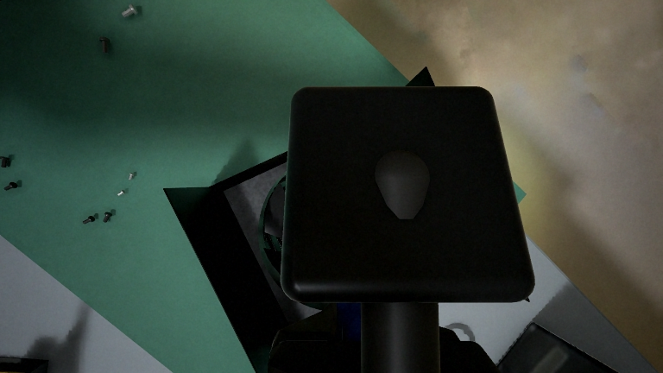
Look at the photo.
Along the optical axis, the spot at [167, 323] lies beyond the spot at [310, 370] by 13.1 centimeters.
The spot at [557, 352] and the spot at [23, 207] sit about 40.6 centimeters from each other.
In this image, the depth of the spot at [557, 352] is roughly 21.6 centimeters.
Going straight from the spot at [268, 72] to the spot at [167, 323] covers 20.6 centimeters.
